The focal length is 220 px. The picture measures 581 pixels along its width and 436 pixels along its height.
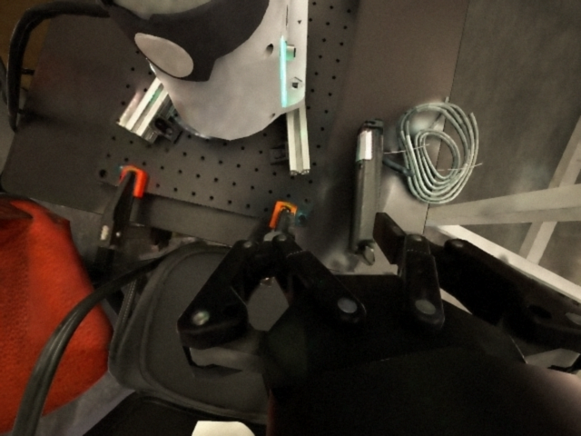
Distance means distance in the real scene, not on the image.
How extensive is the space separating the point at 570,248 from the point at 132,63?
1.762 m

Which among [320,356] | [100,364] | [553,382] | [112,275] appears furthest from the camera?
[112,275]

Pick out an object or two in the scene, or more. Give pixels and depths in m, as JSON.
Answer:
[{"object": "dark grey bar", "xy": [369, 146], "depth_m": 0.279}, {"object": "coiled cord", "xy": [462, 177], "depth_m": 0.313}]

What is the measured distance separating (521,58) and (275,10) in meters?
1.625

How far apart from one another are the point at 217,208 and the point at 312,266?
0.248m

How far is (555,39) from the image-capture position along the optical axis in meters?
1.120

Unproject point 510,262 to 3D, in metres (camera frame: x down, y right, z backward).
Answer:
(0.172, 0.860, -0.867)

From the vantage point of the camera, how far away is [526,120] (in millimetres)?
1095

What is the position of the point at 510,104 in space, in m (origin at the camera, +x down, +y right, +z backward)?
(-0.560, 1.090, -1.099)

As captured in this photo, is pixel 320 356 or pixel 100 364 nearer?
pixel 320 356

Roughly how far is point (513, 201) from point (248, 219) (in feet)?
2.047

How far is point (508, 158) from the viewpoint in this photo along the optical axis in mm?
1083

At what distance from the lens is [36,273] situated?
548 mm

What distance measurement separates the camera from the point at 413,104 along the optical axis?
32.3 cm

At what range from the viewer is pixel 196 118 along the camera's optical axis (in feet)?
0.788

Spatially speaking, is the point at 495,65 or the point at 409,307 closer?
the point at 409,307

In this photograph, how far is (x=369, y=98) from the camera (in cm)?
32.3

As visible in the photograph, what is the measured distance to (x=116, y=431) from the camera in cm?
52.6
